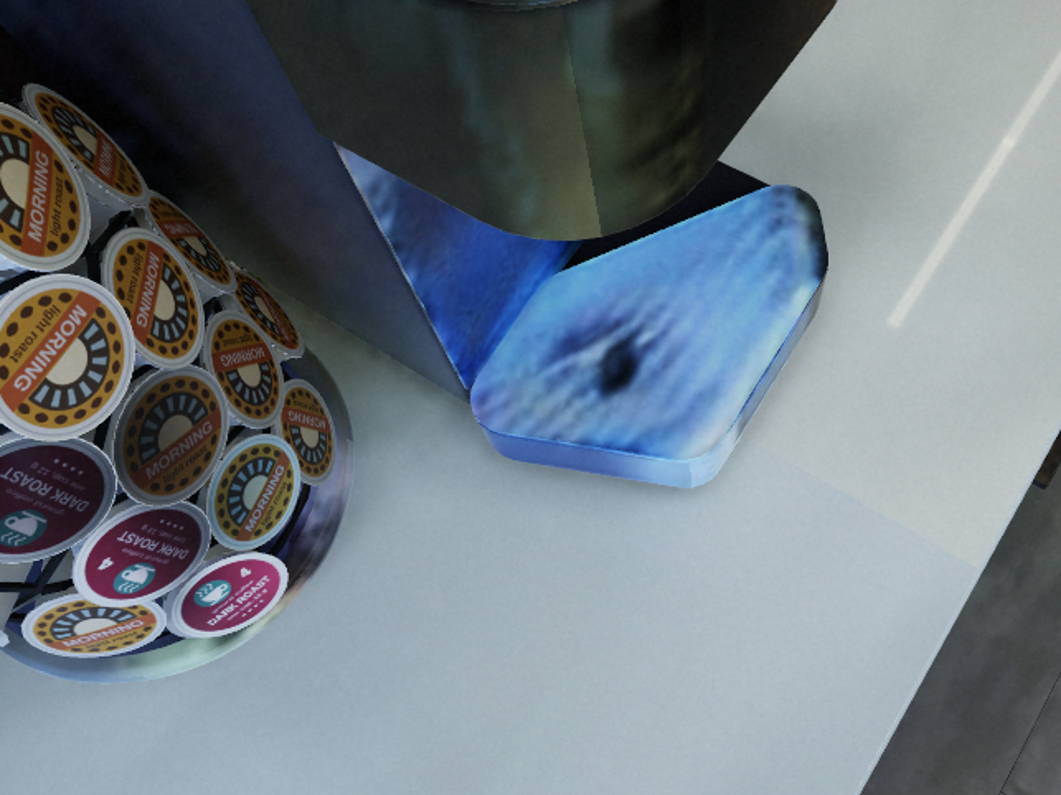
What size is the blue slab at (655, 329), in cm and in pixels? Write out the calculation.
Real size ≈ 16.4 cm
Edge pixels: (570, 469), (736, 199)
Size in pixels = √((736 − 570)² + (469 − 199)²) = 317 px
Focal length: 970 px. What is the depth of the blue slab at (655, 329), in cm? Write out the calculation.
Depth = focal length × real size ÷ size in pixels = 970 × 16.4 ÷ 317 = 50.2 cm
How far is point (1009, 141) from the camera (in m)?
0.550
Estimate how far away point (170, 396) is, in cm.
35.3
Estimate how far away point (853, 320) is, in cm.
51.6
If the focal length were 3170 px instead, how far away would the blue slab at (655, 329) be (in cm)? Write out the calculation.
Depth = focal length × real size ÷ size in pixels = 3170 × 16.4 ÷ 317 = 164.0 cm
